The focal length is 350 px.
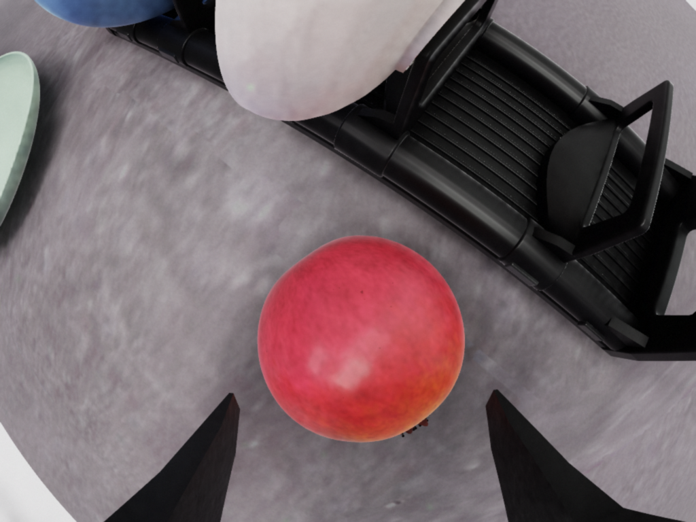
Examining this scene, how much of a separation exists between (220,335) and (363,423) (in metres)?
0.103

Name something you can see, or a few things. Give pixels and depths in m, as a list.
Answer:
- red pomegranate (385, 369): 0.091 m

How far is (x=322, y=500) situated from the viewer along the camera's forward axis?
0.518 feet

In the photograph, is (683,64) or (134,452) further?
(683,64)

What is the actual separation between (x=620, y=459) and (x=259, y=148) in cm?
31.2

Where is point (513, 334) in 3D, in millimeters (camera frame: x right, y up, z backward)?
(89, -40, -168)

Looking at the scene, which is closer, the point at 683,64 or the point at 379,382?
the point at 379,382

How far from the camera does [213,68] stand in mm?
161

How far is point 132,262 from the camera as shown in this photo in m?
0.173

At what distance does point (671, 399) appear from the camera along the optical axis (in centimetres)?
16.1

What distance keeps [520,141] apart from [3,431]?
17.14 inches

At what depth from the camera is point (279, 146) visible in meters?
0.180

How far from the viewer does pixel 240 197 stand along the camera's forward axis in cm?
17.7

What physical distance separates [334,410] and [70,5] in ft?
0.664

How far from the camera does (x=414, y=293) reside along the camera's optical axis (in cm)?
9.9

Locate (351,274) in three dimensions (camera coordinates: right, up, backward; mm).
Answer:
(1, -4, -100)

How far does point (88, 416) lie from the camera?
0.161 metres

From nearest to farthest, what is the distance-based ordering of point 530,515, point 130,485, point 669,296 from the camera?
point 530,515 < point 669,296 < point 130,485
